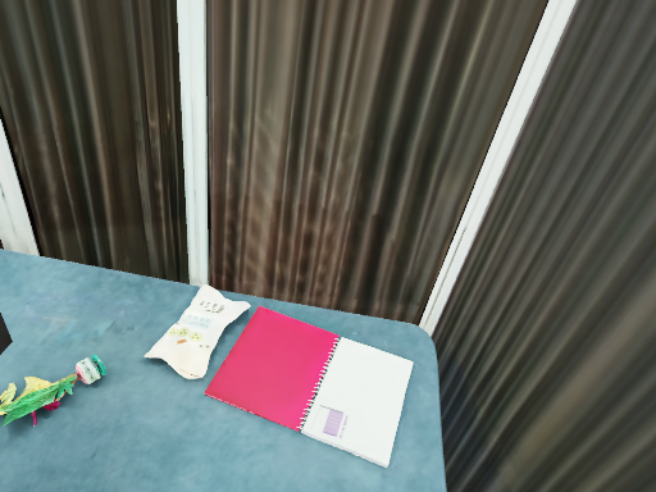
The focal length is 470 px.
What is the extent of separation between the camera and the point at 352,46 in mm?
679

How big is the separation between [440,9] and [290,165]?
0.328 m

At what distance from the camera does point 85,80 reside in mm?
987

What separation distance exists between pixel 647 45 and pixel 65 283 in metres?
0.993

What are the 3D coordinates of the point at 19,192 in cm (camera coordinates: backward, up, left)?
(-98.8, 11.2, 64.7)

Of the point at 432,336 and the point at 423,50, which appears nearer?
the point at 423,50

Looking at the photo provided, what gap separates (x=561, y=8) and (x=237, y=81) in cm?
46.7

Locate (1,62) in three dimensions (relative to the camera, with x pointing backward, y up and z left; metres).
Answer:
(-0.851, 0.333, 0.590)

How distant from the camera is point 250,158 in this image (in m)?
0.798

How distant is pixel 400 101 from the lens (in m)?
0.739

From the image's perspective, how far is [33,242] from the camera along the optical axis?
1071mm

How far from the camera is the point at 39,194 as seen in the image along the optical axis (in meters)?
1.031

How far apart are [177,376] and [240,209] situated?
0.307 meters

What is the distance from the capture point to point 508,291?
815 mm

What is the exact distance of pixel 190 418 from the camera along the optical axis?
72.8cm

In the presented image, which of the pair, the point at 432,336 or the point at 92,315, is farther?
the point at 432,336
